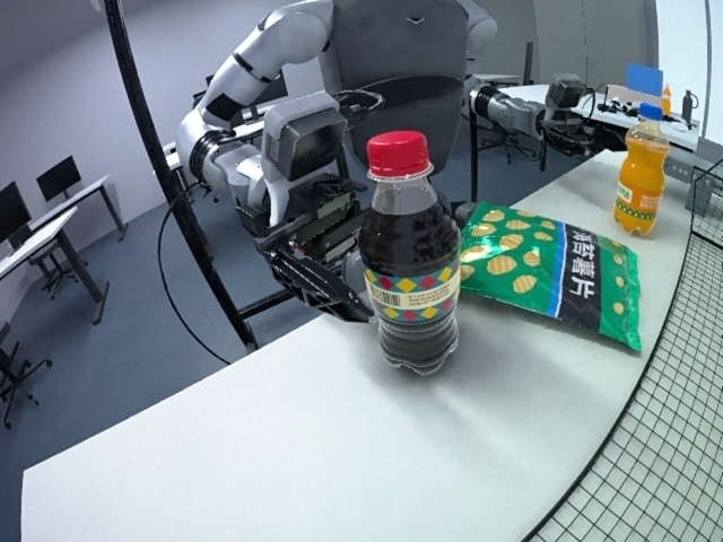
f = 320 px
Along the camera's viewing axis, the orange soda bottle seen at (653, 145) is 8.4 in out.
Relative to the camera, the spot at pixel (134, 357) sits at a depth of 54.3 in.
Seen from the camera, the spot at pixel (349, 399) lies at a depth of 8.2 in.
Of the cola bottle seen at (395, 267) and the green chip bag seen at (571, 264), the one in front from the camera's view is the cola bottle.
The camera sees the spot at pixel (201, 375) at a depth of 48.5 in.
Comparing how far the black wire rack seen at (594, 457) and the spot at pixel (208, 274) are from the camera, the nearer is the black wire rack seen at (594, 457).
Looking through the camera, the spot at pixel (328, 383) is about 8.8 in away.
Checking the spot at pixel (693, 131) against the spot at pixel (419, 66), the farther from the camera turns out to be the spot at pixel (693, 131).
